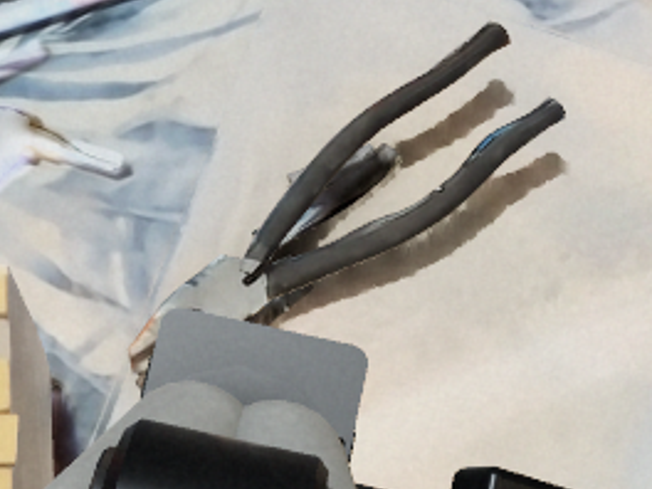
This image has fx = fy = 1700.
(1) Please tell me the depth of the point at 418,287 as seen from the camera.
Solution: 72.1cm
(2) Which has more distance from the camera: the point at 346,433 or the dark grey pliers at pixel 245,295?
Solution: The dark grey pliers at pixel 245,295
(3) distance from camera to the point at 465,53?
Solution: 69.7cm
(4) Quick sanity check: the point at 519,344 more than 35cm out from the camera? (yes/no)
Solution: Yes
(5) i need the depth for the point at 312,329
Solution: 71.2cm
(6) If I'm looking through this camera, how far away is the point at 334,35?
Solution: 76.2cm
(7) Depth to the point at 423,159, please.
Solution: 74.3cm
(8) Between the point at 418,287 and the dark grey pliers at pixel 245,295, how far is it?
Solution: 8.2cm
